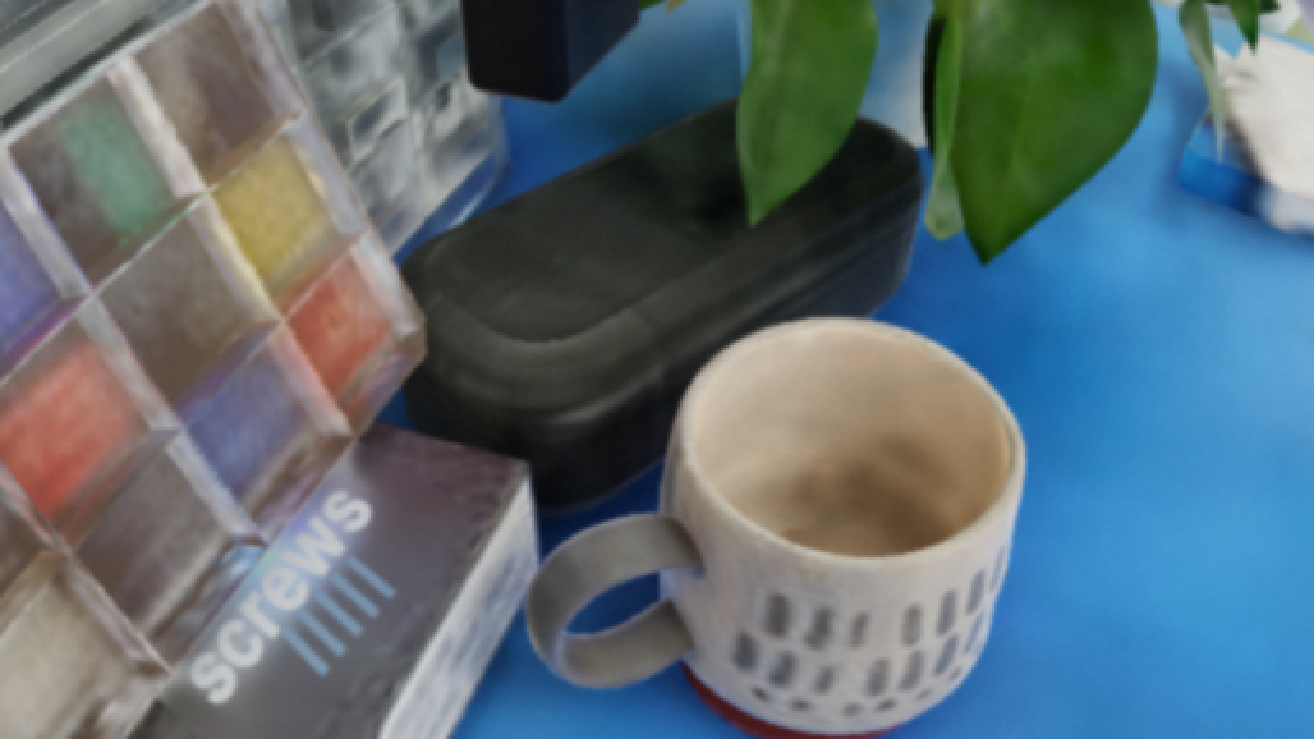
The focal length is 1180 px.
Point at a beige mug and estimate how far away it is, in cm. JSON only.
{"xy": [827, 599], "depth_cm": 28.3}
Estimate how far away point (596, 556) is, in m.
0.294
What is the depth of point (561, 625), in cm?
29.3
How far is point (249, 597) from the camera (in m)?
0.310
